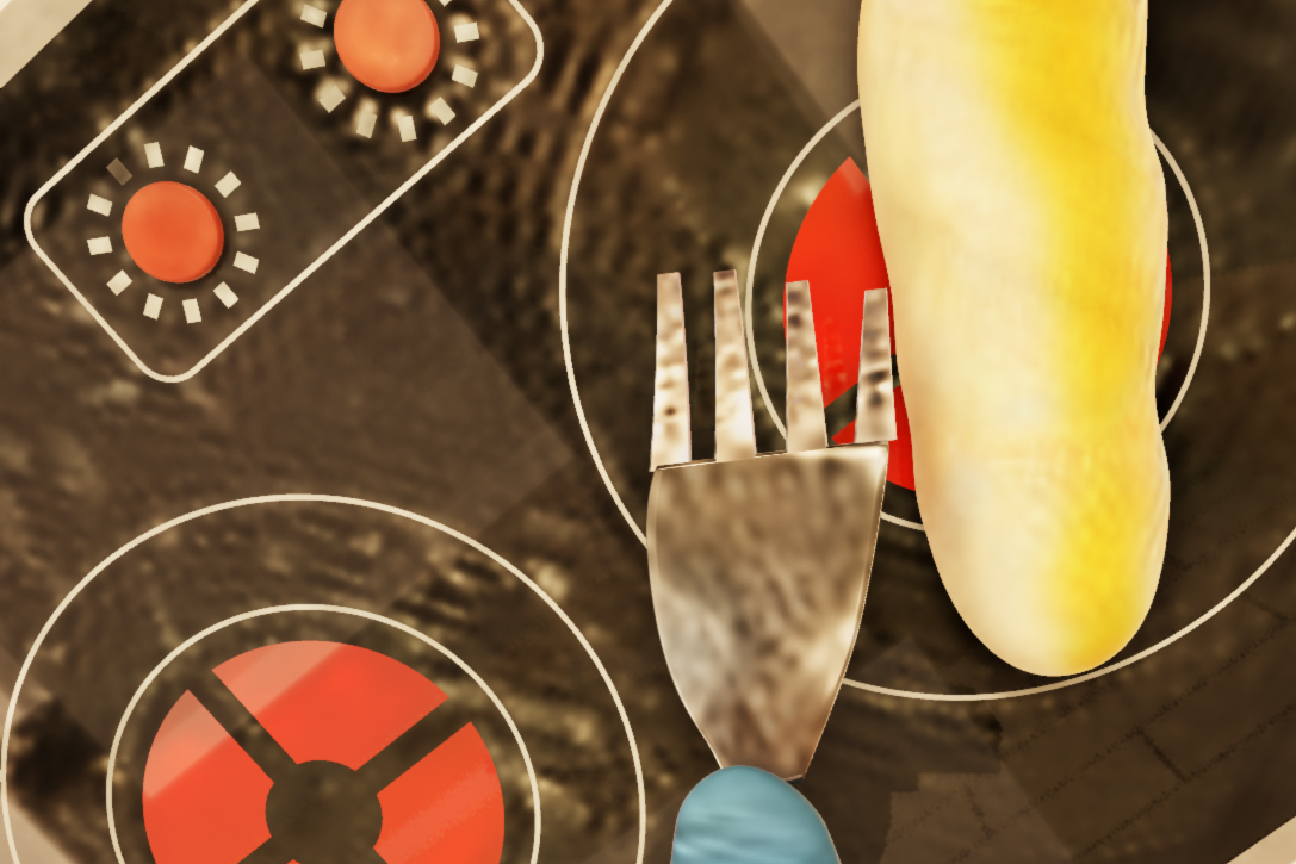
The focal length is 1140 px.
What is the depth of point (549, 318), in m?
0.15
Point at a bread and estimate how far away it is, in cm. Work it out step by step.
Position in the image: (1018, 29)
Edge pixels: (884, 258), (1166, 240)
Apparent span = sqrt((1166 - 884)^2 + (258 - 240)^2) = 283 px
Physical span: about 3.2 cm
Distance = focal length * physical span / apparent span = 1140 * 3.2 / 283 = 12.9 cm
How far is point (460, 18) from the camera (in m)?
0.14
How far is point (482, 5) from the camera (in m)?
0.14
